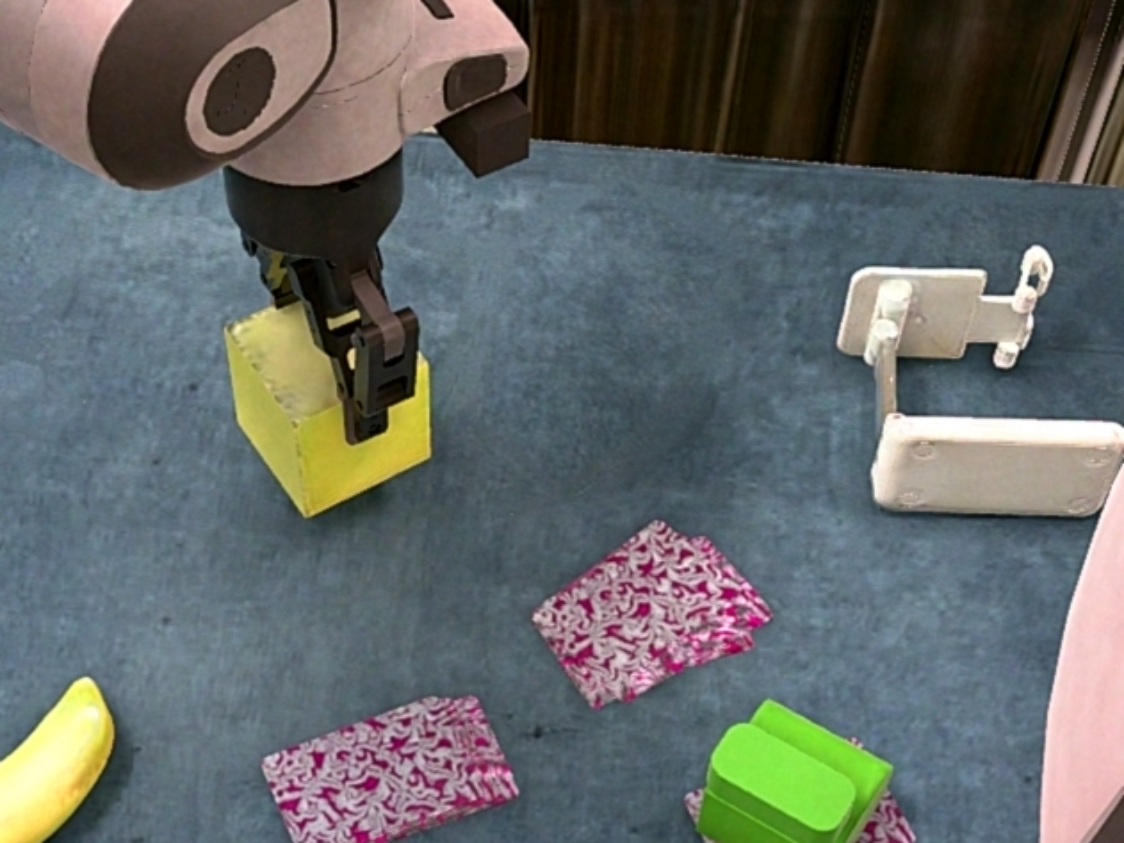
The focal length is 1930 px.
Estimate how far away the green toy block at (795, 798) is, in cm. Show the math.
Actual size: about 7.3 cm
Opposite edges: (714, 752), (858, 835)
Size in the image = sqrt((858 - 714)^2 + (835 - 752)^2) = 166 px
Depth = focal length * actual size / size in the image = 1930 * 7.3 / 166 = 84.9 cm
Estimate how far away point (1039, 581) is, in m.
0.930
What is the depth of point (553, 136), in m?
1.566
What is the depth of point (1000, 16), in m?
1.455
